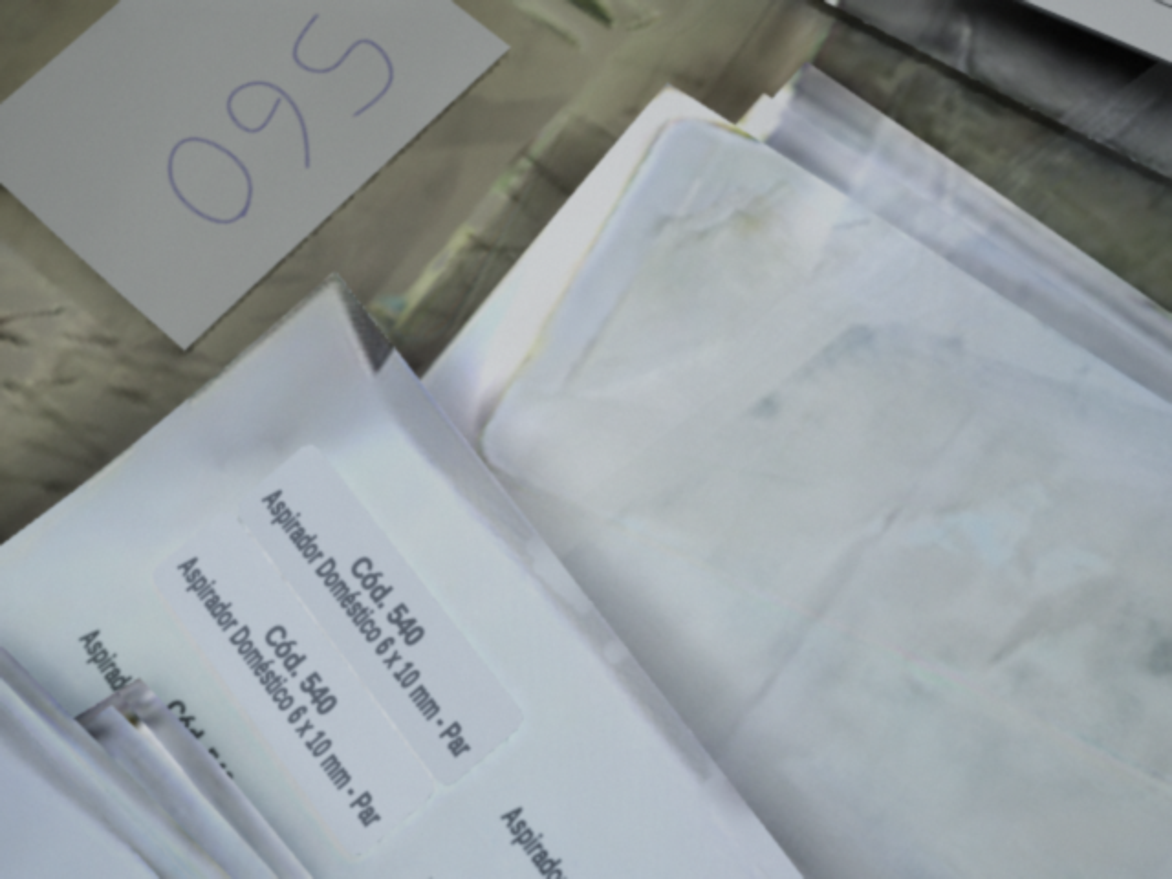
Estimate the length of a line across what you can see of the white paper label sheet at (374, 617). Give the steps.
Physical size ≈ 1.3 cm
Edge pixels: (337, 646), (421, 581)
Size in the image = sqrt((421 - 337)^2 + (646 - 581)^2) = 106 px
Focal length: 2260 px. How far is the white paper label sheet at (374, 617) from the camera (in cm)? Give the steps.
Depth = focal length * physical size / size in the image = 2260 * 1.3 / 106 = 27.7 cm
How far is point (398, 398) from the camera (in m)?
0.271
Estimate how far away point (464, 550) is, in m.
0.265
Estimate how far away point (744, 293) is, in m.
0.289
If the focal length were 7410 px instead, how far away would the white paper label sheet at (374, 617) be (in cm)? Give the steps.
Depth = focal length * physical size / size in the image = 7410 * 1.3 / 106 = 90.9 cm
